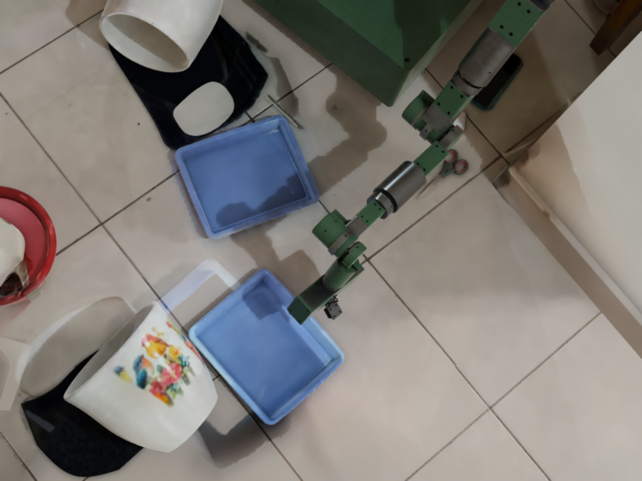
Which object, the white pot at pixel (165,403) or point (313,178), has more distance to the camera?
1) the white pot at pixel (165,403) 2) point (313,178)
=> 2)
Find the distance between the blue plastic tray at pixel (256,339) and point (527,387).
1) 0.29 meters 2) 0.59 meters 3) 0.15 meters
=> 2)
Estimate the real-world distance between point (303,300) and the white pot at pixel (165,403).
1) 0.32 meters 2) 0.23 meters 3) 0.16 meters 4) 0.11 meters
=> 1)
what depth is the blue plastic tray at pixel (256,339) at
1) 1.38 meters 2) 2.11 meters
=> 2)
